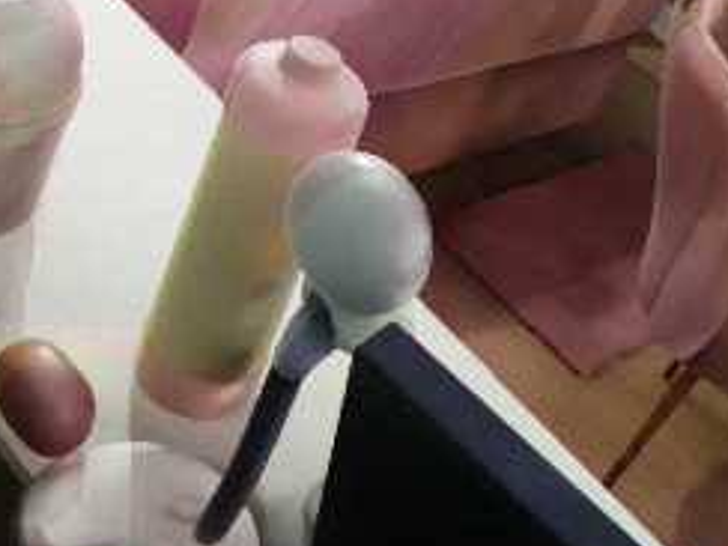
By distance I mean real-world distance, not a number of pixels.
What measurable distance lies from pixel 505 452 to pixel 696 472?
1779 millimetres

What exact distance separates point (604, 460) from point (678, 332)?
43.8cm

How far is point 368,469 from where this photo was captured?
23.83 inches

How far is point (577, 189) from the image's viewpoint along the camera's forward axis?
2.74 m

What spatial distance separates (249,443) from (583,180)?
2.11 meters

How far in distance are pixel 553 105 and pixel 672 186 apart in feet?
3.39

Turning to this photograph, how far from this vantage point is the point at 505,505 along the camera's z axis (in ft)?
1.73

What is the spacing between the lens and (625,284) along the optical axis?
2528 millimetres

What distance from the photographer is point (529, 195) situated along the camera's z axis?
2655mm

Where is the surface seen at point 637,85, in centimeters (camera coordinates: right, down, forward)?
(71.4, -49.2, 325.6)

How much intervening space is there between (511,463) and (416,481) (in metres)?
0.06

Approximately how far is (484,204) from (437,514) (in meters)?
2.02

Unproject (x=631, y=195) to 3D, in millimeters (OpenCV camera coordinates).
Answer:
(601, -174, 2802)

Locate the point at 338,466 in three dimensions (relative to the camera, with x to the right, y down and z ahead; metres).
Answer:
(-0.012, 0.095, 0.628)

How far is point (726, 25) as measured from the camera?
188.5 cm

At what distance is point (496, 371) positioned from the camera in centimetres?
223.2

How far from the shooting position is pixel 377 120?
2.31 metres

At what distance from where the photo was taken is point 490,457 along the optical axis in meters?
0.53
